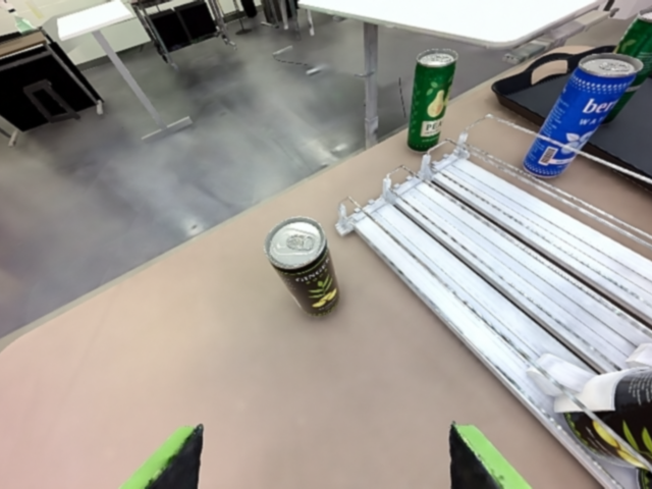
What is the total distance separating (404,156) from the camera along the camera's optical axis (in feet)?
1.387

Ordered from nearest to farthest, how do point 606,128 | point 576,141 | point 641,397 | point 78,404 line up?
point 641,397 < point 78,404 < point 576,141 < point 606,128

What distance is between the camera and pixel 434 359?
0.242 meters

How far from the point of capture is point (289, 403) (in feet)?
0.793

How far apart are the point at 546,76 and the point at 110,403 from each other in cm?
85.2

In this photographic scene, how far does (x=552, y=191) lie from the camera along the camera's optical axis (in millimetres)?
333

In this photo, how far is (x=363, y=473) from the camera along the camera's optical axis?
20.4 cm

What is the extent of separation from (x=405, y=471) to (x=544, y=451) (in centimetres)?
11.0

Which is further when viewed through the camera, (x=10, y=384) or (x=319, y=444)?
(x=10, y=384)

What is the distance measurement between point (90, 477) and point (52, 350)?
0.168 metres

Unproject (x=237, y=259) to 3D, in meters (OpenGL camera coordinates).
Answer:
(-0.123, -0.021, -0.353)

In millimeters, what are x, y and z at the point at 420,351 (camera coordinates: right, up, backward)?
(95, -108, -248)

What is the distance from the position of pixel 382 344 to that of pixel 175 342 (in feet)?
0.783

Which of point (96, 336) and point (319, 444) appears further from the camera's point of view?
point (96, 336)

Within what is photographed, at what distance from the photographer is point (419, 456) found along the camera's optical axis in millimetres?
204

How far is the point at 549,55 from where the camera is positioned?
1.538 feet

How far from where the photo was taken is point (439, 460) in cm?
20.1
